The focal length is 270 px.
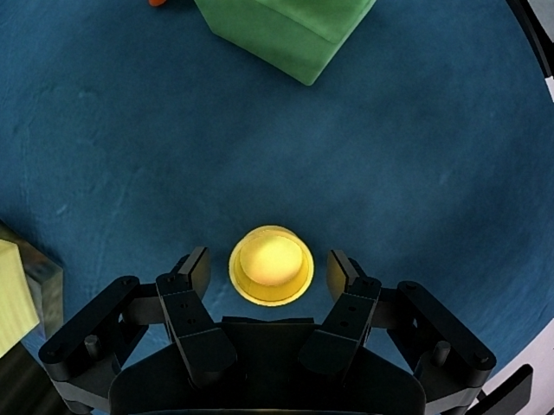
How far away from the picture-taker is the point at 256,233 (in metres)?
0.141

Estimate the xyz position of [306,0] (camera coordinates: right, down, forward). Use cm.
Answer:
(1.0, -6.8, 7.0)

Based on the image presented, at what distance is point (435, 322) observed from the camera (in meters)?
0.076

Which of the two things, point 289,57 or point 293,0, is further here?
point 289,57

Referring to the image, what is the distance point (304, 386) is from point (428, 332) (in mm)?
51

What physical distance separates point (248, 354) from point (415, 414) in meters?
0.047

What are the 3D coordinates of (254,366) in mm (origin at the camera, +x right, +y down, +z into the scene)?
(-6, 42, 63)

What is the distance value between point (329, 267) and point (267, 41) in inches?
4.74

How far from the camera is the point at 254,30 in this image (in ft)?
0.330

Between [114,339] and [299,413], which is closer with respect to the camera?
[299,413]

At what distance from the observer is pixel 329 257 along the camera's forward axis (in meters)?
0.149

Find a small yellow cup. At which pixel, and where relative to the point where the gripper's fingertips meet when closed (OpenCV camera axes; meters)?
(275, 277), offset (0.004, 0.012, 0.014)

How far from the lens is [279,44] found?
0.337ft

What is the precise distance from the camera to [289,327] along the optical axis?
0.080m

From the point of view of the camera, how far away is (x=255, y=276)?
0.165 m

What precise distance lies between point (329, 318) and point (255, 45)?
12.6cm

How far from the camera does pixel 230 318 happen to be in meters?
0.085

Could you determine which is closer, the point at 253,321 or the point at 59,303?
the point at 253,321
